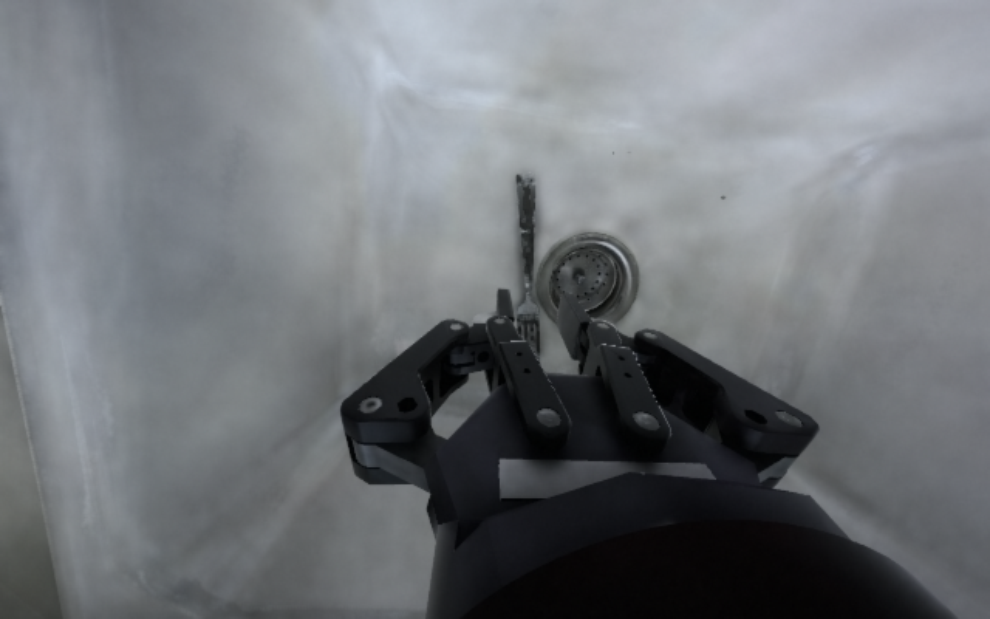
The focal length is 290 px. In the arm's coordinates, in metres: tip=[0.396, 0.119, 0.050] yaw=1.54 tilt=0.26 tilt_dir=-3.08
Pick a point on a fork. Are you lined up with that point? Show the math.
Fork: at (525, 200)
Spot straight below the gripper: (513, 280)
Gap right in the image ≈ 0.005 m
Gap up in the image ≈ 0.084 m
Image right, in the arm's axes = (cos(yaw), sin(yaw)) = (cos(1.54), sin(1.54)) = (0.031, 1.000)
Image up, in the arm's axes = (-sin(yaw), cos(yaw)) = (-1.000, 0.031)
Move = gap right × image right + gap up × image up = 0.005 × (0.031, 1.000) + 0.084 × (-1.000, 0.031) = (-0.084, 0.008) m
Goal = tip + move = (0.396, 0.119) + (-0.084, 0.008) = (0.312, 0.127) m
Length of the move = √((-0.084)² + 0.008²) = 0.084 m
Lined up (within 0.02 m)? 0.084 ≥ 0.02, so no
